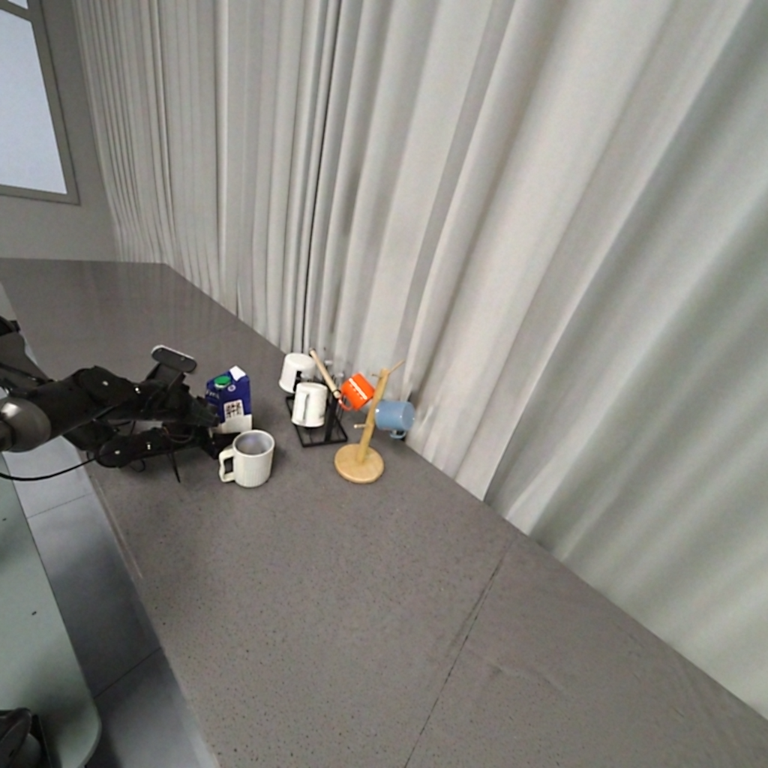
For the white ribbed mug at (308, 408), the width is 8 centimetres.
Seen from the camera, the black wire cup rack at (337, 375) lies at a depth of 89 centimetres.
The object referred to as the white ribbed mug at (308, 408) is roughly 11 centimetres long.
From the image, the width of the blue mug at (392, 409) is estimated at 9 centimetres.
